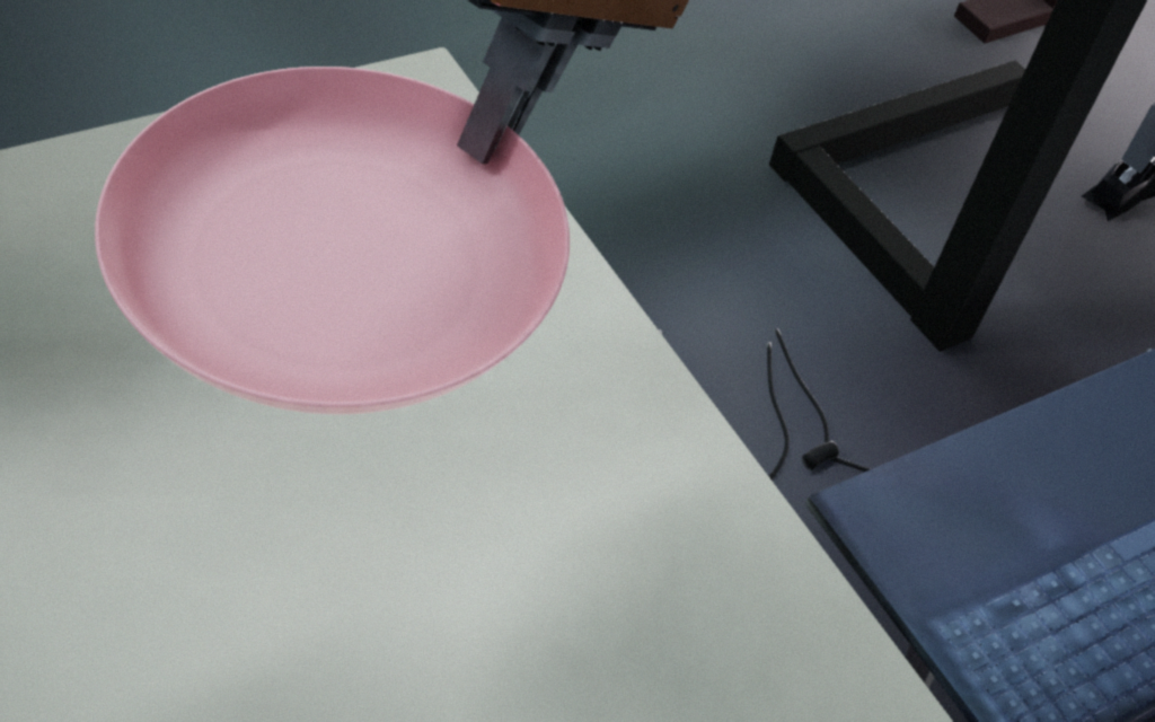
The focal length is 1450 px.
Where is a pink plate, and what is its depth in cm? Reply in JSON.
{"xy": [217, 263], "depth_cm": 60.8}
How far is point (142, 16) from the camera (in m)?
2.192
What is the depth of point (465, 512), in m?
0.791
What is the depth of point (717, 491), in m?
0.824
